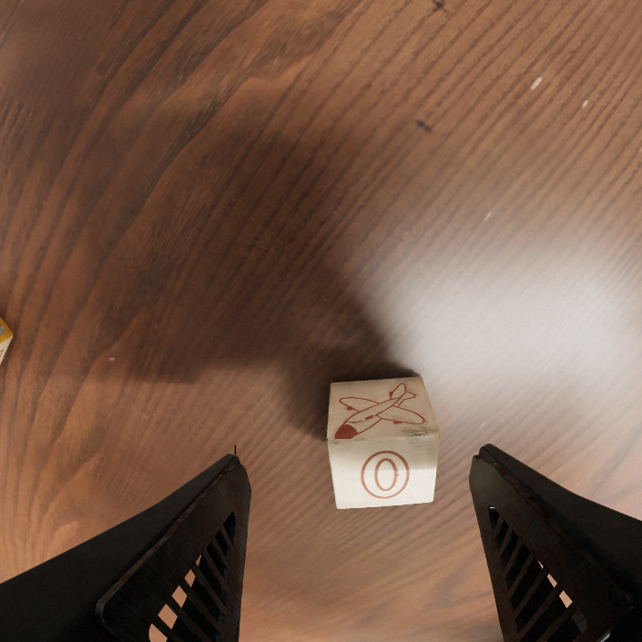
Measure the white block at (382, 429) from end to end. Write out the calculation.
True size ≈ 3.9 cm
Endpoints: (379, 379), (388, 505)
Size in the image = √((388 − 379)² + (505 − 379)²) = 126 px
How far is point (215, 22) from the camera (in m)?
0.07
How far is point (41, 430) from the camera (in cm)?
13.8
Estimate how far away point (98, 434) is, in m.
0.14
